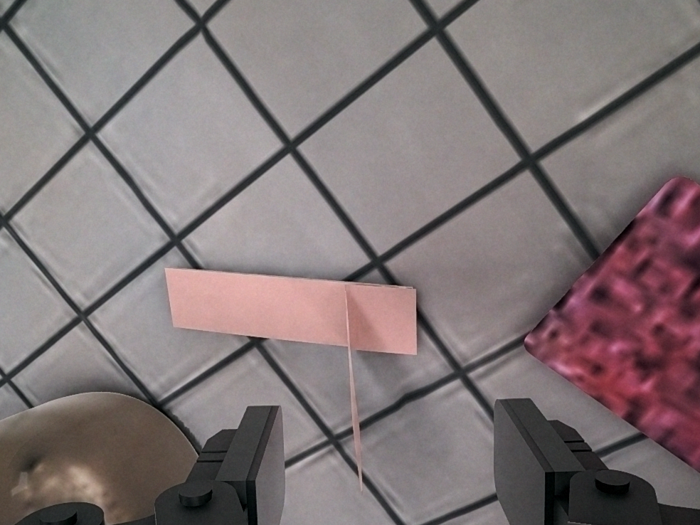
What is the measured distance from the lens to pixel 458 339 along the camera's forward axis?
0.613 ft

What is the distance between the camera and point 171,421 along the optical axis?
0.23m

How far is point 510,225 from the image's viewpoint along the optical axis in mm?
172

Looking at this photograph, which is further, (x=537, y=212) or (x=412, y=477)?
(x=412, y=477)

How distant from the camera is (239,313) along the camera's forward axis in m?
0.20

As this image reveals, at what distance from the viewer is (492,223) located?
0.17m

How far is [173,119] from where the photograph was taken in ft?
0.62

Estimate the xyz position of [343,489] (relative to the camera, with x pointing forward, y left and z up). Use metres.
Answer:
(0.217, 0.002, -0.070)

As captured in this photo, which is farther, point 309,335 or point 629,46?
point 309,335

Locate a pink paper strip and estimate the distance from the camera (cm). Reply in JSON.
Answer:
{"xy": [301, 306], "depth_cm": 19.4}

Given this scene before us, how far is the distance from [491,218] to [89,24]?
0.12 meters

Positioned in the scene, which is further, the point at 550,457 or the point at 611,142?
the point at 611,142

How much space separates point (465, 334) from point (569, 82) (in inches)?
2.71

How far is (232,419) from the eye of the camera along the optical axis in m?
0.22

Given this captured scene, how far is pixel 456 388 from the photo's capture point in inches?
7.58

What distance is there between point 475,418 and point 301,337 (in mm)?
53

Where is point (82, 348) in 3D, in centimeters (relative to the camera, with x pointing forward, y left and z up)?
(22.9, 8.7, -2.8)

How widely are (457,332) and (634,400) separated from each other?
4.7 centimetres
